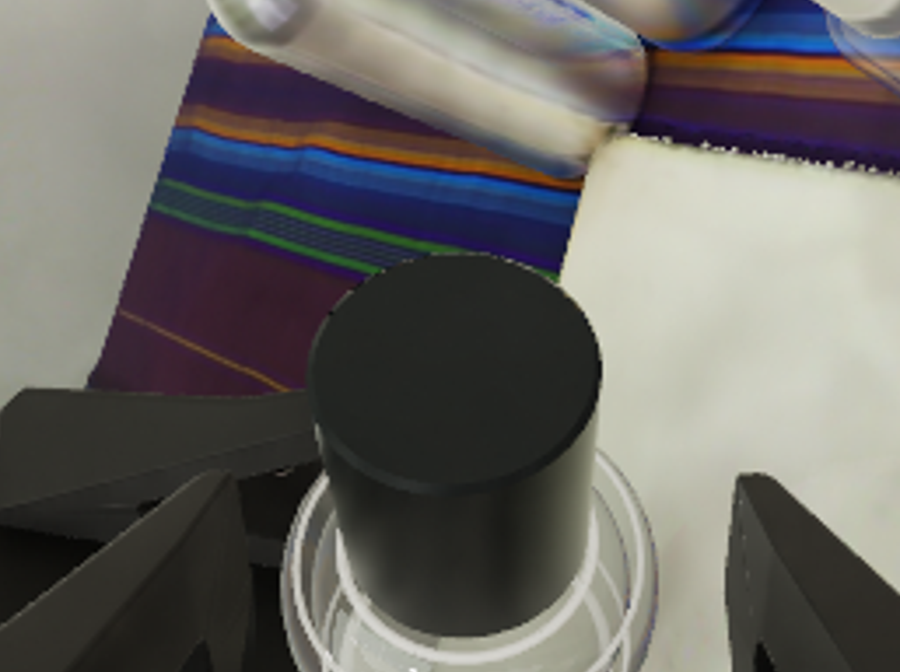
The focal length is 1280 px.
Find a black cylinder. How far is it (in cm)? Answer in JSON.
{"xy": [411, 439], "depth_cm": 11.3}
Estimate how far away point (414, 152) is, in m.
0.484
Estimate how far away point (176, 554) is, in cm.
9.3
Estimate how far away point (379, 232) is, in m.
0.488
